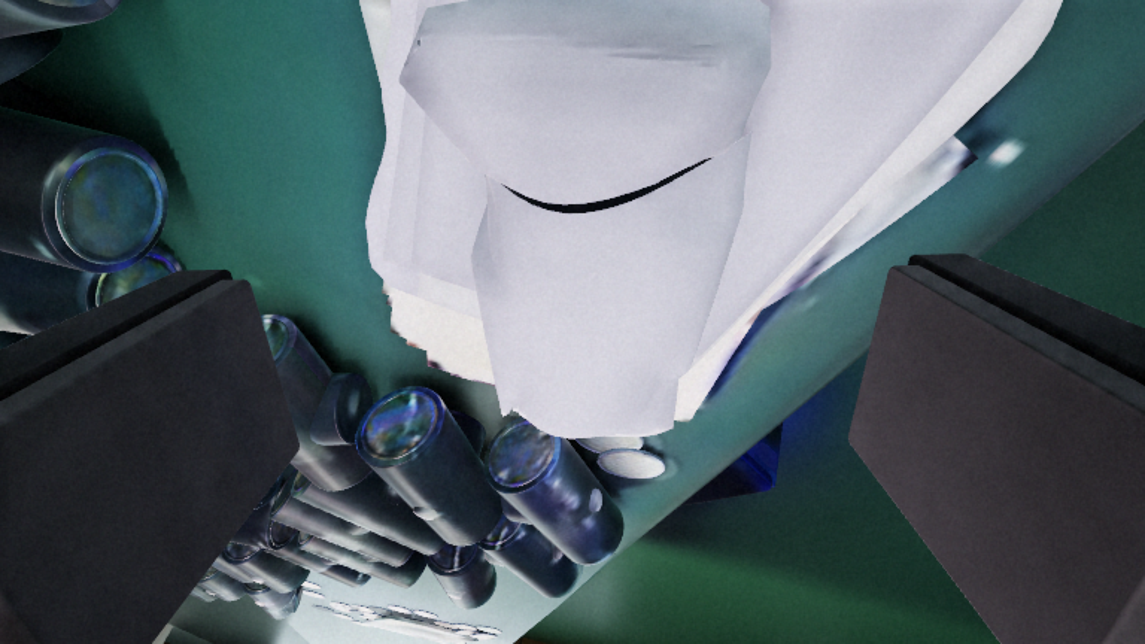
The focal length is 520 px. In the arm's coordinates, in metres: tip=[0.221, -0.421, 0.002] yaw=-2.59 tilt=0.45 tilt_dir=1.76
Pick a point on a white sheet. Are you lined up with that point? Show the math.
White sheet: at (397, 255)
Where the gripper would land: (607, 188)
Error right in the image: about -0.089 m
Error up in the image: about -0.079 m
Image right, in the arm's axes = (cos(yaw), sin(yaw)) = (cos(-2.59), sin(-2.59)) = (-0.852, -0.524)
Image up, in the arm's axes = (-sin(yaw), cos(yaw)) = (0.524, -0.852)
Move = error right * image right + error up * image up = -0.089 * (-0.852, -0.524) + (-0.079) * (0.524, -0.852) = (0.034, 0.114) m
Target = tip + move = (0.221, -0.421) + (0.034, 0.114) = (0.255, -0.307) m
Length of the move = sqrt(0.034^2 + 0.114^2) = 0.119 m
Lined up (within 0.02 m)? 0.119 >= 0.02, so no
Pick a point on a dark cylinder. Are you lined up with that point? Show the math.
Dark cylinder: at (403, 419)
Where the gripper would land: (607, 188)
Error right in the image: about -0.105 m
Error up in the image: about -0.175 m
Image right, in the arm's axes = (cos(yaw), sin(yaw)) = (cos(-2.59), sin(-2.59)) = (-0.852, -0.524)
Image up, in the arm's axes = (-sin(yaw), cos(yaw)) = (0.524, -0.852)
Move = error right * image right + error up * image up = -0.105 * (-0.852, -0.524) + (-0.175) * (0.524, -0.852) = (-0.002, 0.204) m
Target = tip + move = (0.221, -0.421) + (-0.002, 0.204) = (0.219, -0.217) m
Length of the move = sqrt((-0.002)^2 + 0.204^2) = 0.204 m
Lined up (within 0.02 m)? 0.204 >= 0.02, so no
